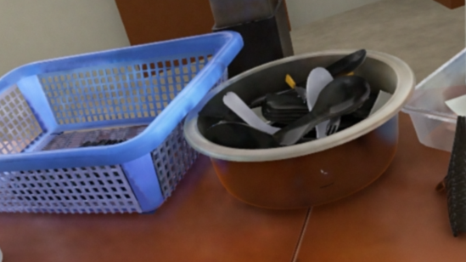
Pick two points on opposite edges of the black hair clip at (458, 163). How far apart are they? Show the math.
Actual size: about 11.2 cm
Edges: (453, 233), (462, 116)
Apparent size = sqrt((462 - 453)^2 + (233 - 116)^2) = 117 px
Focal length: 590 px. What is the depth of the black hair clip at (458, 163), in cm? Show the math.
Distance = focal length * actual size / apparent size = 590 * 11.2 / 117 = 56.5 cm
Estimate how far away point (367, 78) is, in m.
0.735
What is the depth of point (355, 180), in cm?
63.3
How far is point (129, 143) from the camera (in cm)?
64.6
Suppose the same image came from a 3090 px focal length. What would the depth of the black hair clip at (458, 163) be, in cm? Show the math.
Distance = focal length * actual size / apparent size = 3090 * 11.2 / 117 = 295.8 cm
